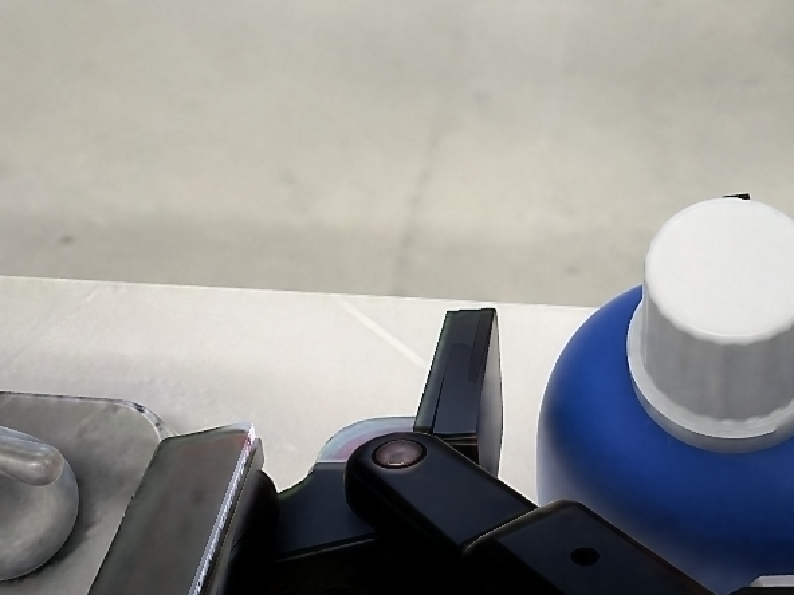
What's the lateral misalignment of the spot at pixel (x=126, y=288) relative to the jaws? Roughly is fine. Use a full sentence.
The TCP must translate sideways to align with the spot at pixel (x=126, y=288), by 6 in to the left.
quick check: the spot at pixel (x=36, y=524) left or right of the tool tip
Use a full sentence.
To center on the spot at pixel (x=36, y=524), the arm must translate left.
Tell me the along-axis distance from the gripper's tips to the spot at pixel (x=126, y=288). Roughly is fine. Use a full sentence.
The approach depth from the fingertips to the spot at pixel (x=126, y=288) is about 4 in.
